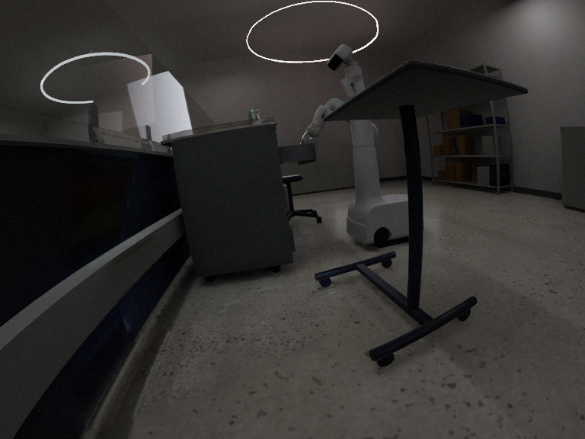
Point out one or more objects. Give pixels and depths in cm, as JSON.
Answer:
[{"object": "drawer", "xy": [298, 155], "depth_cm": 135.3}]

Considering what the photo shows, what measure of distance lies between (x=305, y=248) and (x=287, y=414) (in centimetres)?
136.0

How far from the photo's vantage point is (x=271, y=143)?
4.229ft

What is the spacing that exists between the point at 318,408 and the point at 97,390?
70.5 centimetres

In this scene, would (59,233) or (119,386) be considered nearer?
(59,233)

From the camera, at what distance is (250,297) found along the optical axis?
1.226m

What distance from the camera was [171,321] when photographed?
3.412 ft

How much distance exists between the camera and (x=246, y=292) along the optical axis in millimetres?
1287

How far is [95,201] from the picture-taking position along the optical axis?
0.741m

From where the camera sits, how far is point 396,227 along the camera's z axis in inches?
63.08

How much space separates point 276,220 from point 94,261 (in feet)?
3.031

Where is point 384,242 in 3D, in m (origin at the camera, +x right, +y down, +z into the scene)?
(0.613, 0.155, 1.627)

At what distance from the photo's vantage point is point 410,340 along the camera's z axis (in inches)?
25.70

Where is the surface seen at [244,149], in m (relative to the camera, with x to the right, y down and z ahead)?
(-0.251, -0.361, 1.275)

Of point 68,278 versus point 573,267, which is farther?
point 573,267

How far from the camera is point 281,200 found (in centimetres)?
135.4

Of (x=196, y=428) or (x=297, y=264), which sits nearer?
(x=196, y=428)

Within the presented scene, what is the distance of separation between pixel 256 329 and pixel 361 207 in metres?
1.061
